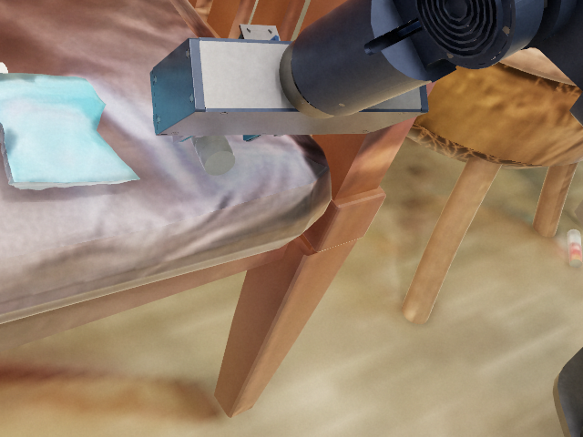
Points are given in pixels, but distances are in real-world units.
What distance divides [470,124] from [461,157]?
9.6cm

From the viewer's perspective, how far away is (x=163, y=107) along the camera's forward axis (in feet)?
1.698

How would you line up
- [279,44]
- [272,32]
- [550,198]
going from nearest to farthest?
[279,44] → [272,32] → [550,198]

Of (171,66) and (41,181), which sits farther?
(41,181)

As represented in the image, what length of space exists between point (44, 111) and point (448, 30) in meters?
0.313

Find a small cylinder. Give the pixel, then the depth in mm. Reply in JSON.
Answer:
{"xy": [577, 252], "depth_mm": 1455}

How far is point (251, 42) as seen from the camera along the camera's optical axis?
491mm

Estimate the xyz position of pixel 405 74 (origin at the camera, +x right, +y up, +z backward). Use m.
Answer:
(0.055, 0.069, -0.409)

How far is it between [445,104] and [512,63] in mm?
105

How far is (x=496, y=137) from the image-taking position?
3.539 ft

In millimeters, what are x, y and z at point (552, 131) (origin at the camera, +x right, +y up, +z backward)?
(326, 109, -1067)

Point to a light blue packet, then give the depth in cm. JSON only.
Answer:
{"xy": [37, 137], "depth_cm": 56.7}

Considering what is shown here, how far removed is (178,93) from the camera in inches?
19.37

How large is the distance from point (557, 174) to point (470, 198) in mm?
316

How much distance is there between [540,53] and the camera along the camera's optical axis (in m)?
0.973

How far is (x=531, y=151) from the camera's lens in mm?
1100

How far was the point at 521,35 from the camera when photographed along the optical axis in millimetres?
365

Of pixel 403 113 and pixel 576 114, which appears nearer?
pixel 576 114

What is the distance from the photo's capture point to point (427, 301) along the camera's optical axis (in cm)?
121.9
